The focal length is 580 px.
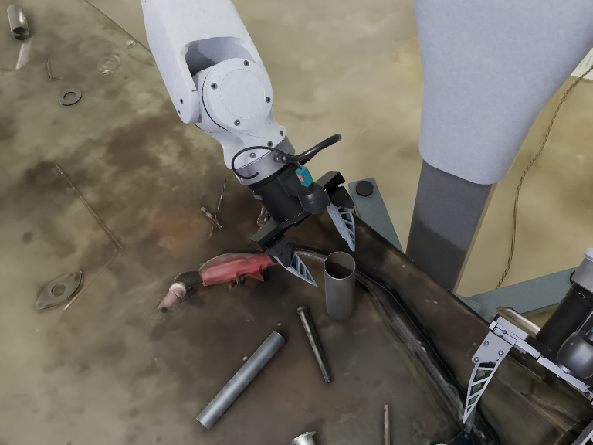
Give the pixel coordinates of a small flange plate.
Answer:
[70,281]

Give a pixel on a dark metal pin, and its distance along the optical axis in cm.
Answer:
(316, 350), 81.1 cm

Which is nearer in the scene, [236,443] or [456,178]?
[236,443]

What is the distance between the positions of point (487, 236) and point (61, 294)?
1386 millimetres

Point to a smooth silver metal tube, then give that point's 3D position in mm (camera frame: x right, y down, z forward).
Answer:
(228,392), at (-92, 228, 776)

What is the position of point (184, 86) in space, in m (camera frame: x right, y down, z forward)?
(-0.119, -0.145, 0.616)

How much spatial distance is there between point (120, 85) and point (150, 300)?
1.598 feet

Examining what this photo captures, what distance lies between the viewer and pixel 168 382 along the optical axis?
31.96 inches

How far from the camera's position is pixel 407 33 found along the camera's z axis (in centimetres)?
241.7

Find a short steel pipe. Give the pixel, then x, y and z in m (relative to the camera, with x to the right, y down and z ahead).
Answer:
(19, 22), at (-0.585, -0.422, 1.219)

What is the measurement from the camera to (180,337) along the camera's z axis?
848 millimetres

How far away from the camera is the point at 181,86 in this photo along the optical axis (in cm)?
62.0

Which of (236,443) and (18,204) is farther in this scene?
(18,204)

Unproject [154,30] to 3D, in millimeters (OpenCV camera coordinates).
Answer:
(-161, -217, 653)

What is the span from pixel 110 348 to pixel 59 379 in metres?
0.079

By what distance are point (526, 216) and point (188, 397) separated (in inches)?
57.03

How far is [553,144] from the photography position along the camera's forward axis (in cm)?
204.7

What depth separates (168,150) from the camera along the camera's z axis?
1.043 meters

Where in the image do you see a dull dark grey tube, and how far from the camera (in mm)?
(340, 268), 790 mm

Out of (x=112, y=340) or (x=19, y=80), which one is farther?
(x=19, y=80)

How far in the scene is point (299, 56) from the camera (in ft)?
7.848

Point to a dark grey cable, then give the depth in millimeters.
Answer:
[449, 383], 756 millimeters

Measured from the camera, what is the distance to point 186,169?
40.02 inches
